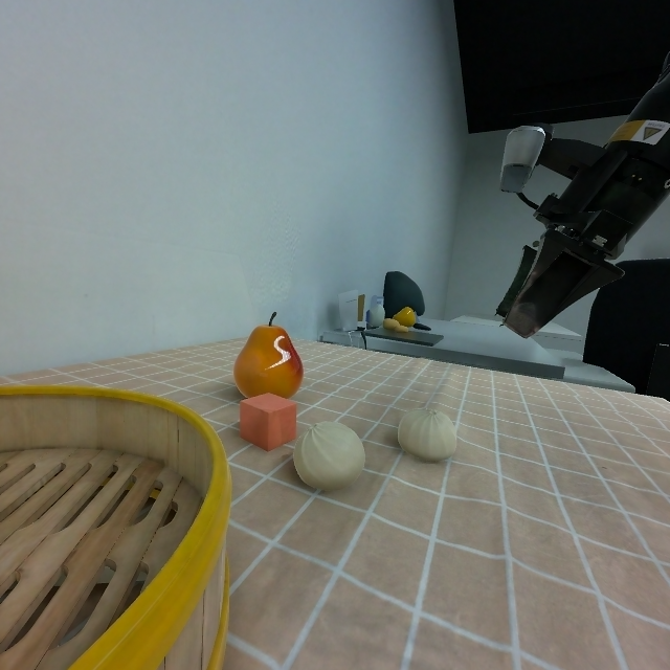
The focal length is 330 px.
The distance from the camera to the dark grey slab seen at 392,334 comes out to 45.0 inches.
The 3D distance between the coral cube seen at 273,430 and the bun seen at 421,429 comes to 4.8 inches.
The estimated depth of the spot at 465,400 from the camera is 17.6 inches.
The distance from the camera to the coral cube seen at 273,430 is 10.7 inches.
